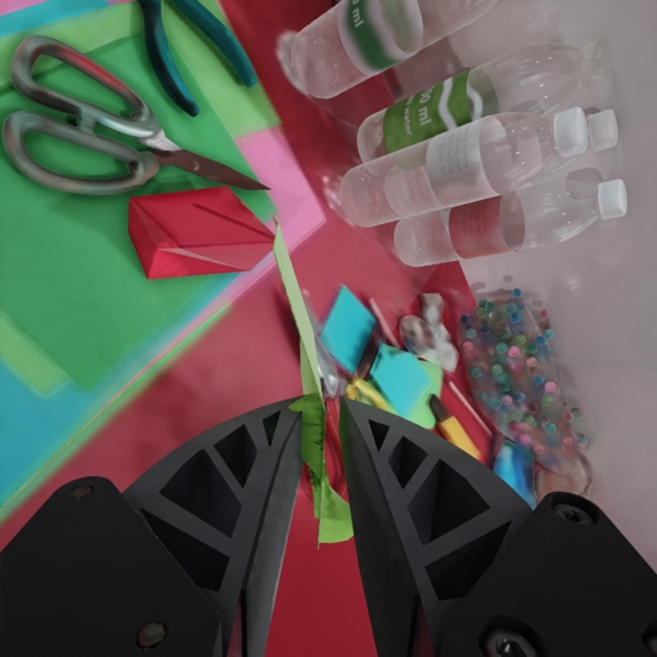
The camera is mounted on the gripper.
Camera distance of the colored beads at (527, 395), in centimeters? 65.2 centimetres
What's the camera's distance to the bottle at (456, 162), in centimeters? 36.6 centimetres
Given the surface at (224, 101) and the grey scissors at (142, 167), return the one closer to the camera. The grey scissors at (142, 167)
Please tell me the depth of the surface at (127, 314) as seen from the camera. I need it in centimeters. 30.3 centimetres
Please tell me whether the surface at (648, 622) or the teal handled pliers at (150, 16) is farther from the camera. The teal handled pliers at (150, 16)
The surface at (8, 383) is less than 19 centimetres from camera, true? No
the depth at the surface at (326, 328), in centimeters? 43.8 centimetres
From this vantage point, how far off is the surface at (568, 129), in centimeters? 32.3 centimetres
